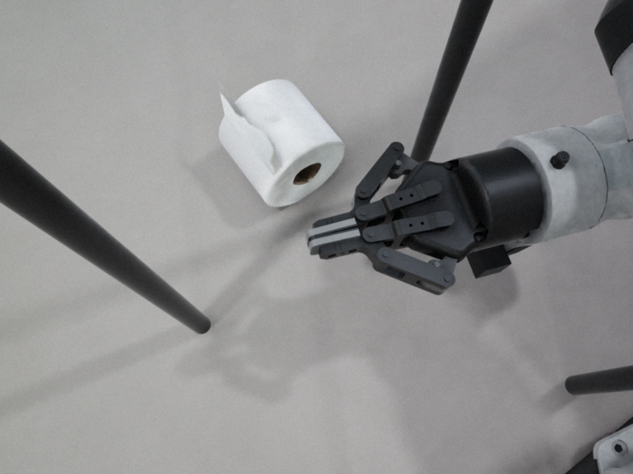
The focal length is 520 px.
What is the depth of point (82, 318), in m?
0.624
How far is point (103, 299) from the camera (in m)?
0.631
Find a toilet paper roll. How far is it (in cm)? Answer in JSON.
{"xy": [274, 159], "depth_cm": 55.7}
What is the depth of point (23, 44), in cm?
75.6
